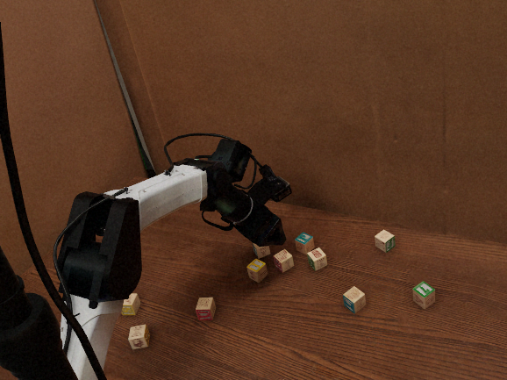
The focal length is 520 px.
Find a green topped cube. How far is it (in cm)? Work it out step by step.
Location: (420, 293)
Opposite edges: (414, 286), (433, 302)
Size in the image = √((433 − 414)² + (302 − 286)²) = 25 px
Physical size ≈ 4.6 cm
Depth = focal length × physical size / size in the image = 520 × 4.6 / 25 = 95.7 cm
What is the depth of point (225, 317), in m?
1.016
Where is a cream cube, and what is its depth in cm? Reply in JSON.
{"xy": [281, 260], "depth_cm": 108.8}
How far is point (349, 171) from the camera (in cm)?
117.5
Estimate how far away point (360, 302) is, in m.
0.975
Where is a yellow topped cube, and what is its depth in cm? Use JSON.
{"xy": [260, 269], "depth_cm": 107.4}
